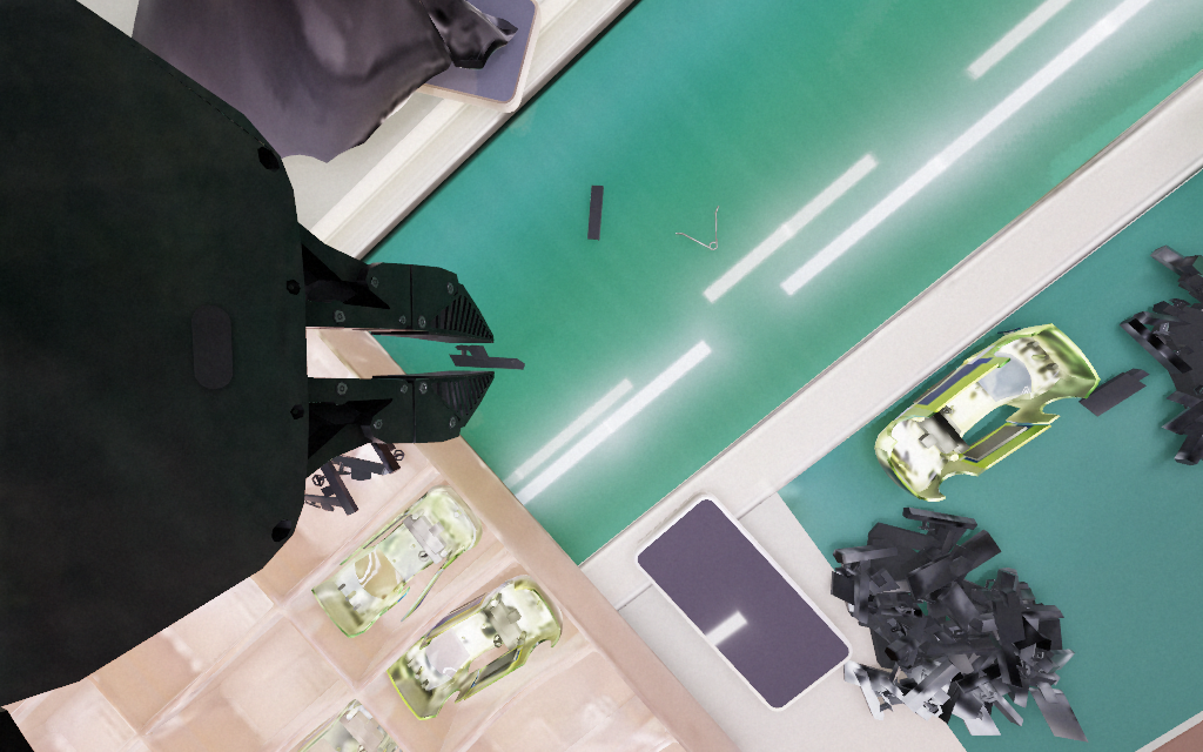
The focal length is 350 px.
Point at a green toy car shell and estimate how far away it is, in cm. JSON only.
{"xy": [983, 383], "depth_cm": 24.4}
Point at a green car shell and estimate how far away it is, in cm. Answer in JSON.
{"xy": [428, 519], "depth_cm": 26.2}
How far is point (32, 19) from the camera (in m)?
0.04
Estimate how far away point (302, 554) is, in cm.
26.9
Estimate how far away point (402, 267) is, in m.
0.12
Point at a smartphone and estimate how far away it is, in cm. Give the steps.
Location: (751, 629)
Endpoints: (665, 520), (817, 684)
Size in the image = sqrt((817 - 665)^2 + (684 - 520)^2) = 224 px
Real size ≈ 16.3 cm
Depth = focal length * real size / size in the image = 350 * 16.3 / 224 = 25.5 cm
